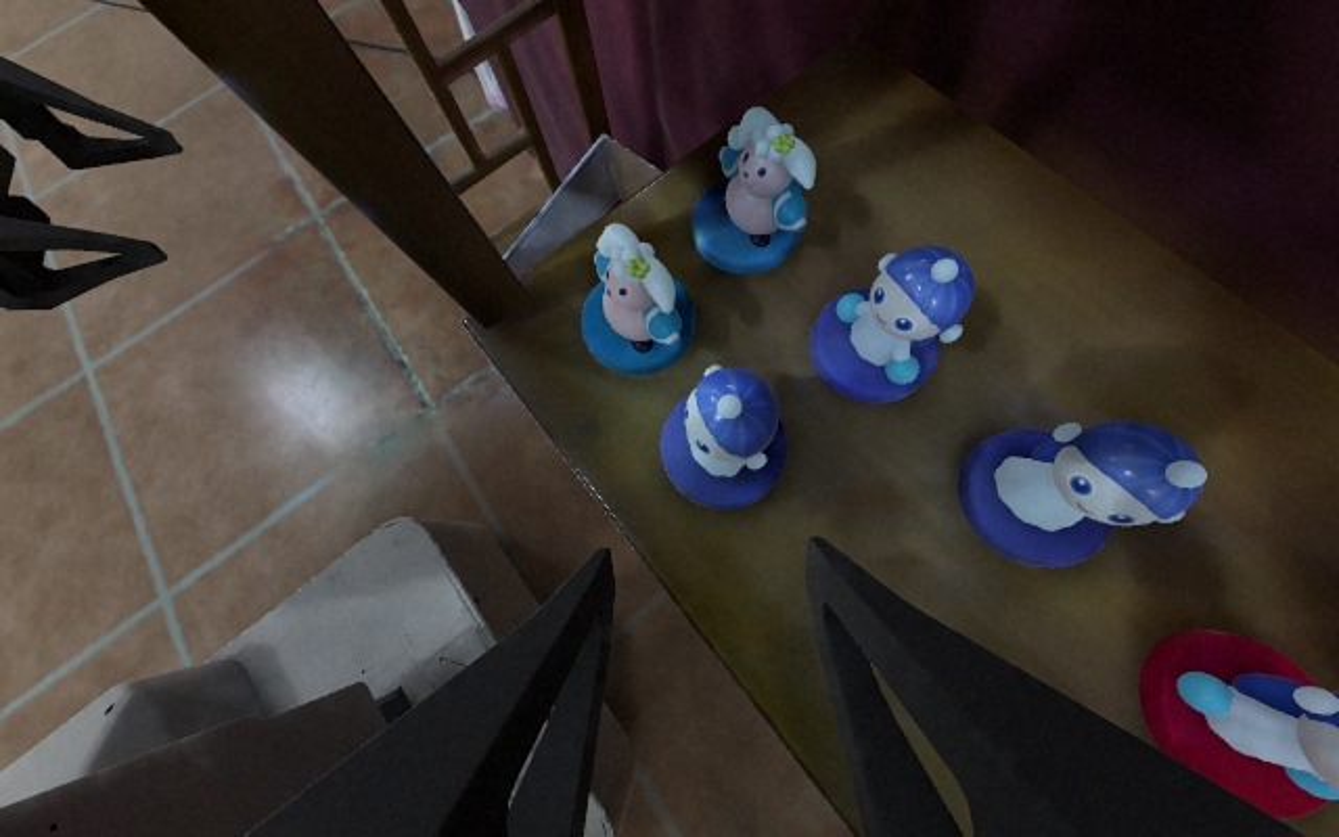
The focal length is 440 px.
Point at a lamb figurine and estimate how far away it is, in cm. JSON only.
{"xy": [655, 317], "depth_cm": 14.8}
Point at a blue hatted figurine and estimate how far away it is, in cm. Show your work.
Pixel: (708, 461)
Opposite edges: (681, 399), (776, 482)
Span in pixels = sqrt((776 - 681)^2 + (482 - 399)^2) = 126 px
Physical span ≈ 4.4 cm
Depth = focal length * physical span / span in pixels = 440 * 4.4 / 126 = 15.4 cm
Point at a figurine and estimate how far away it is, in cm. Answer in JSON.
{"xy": [766, 181], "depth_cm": 15.1}
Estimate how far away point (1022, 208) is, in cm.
18.0
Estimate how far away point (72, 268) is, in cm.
26.8
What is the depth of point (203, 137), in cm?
114.8
